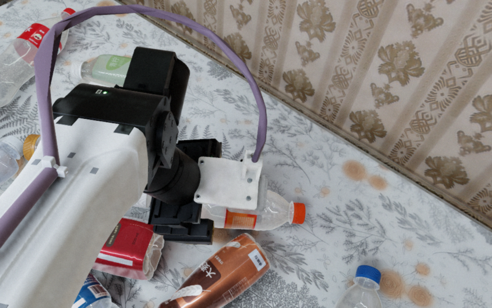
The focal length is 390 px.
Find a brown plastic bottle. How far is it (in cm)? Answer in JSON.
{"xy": [241, 274], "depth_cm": 46.0}
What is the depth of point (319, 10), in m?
0.576
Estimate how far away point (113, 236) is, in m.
0.462
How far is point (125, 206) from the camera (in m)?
0.254
